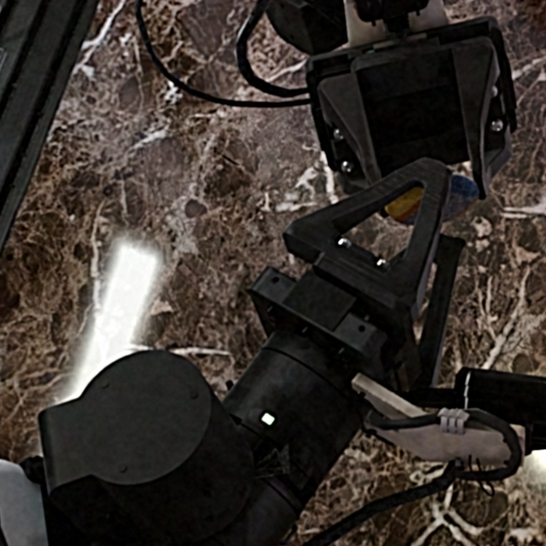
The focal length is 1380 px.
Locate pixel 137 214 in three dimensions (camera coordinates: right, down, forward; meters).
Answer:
(-0.097, -0.042, 0.981)

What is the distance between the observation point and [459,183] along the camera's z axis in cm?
63.2

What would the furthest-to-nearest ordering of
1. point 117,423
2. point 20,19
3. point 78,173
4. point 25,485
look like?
point 20,19 → point 78,173 → point 25,485 → point 117,423

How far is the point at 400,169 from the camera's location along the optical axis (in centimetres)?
62.3

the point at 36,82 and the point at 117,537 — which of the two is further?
the point at 36,82

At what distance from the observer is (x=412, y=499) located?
0.621 m

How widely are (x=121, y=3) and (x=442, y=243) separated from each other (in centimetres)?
52.2

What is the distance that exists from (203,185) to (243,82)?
0.337ft

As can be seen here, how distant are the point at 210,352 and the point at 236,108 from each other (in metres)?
0.215

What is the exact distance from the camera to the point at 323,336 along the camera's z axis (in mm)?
583

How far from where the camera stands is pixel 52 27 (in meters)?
1.105

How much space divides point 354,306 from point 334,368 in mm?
29

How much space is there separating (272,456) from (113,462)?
0.084 meters

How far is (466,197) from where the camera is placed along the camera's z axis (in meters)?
0.642

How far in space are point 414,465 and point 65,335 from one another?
25.3cm

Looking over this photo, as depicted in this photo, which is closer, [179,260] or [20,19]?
[179,260]

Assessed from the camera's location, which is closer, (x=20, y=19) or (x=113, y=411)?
(x=113, y=411)

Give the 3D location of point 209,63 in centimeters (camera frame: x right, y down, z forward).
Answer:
(-4.9, -16.2, 106.1)

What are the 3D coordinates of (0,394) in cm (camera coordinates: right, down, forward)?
(-17.9, 8.0, 90.6)

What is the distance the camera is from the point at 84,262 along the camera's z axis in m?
0.961

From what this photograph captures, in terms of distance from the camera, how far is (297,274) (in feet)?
3.061

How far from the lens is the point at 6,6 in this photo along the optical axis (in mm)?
1136

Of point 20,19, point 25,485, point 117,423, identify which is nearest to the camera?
point 117,423
